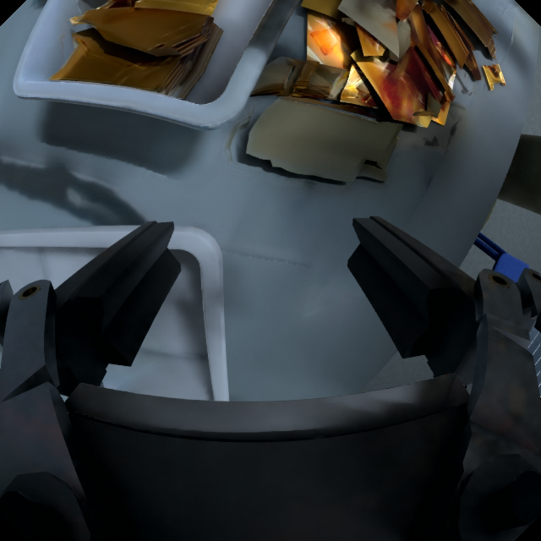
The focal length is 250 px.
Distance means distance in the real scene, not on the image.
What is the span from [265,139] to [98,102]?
5.73 inches

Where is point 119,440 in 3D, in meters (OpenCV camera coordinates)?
(-0.016, 0.018, 0.019)

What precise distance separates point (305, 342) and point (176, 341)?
0.180 meters

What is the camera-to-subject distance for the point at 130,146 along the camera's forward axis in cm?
21.6

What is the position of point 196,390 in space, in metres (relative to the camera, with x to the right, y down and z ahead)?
(-0.095, 0.154, 0.288)

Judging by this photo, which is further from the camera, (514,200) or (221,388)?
(514,200)

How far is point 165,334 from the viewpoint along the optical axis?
317 mm

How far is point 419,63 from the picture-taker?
172 millimetres

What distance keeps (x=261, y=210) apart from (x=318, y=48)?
186 millimetres

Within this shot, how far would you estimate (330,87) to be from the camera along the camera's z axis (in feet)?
0.647

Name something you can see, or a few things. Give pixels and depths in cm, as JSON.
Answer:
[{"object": "folded cardboard blanks", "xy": [134, 31], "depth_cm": 11.2}, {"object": "flattened grey carton", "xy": [286, 144], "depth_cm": 20.9}, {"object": "printed carton blank", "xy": [408, 96], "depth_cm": 19.0}]

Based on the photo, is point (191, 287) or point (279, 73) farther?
point (191, 287)

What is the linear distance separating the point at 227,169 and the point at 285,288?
0.150 metres

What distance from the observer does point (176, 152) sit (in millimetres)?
224

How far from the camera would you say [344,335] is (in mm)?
335

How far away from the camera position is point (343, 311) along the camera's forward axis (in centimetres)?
31.7

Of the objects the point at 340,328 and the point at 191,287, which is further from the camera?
the point at 340,328

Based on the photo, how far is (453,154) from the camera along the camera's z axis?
23.0 cm
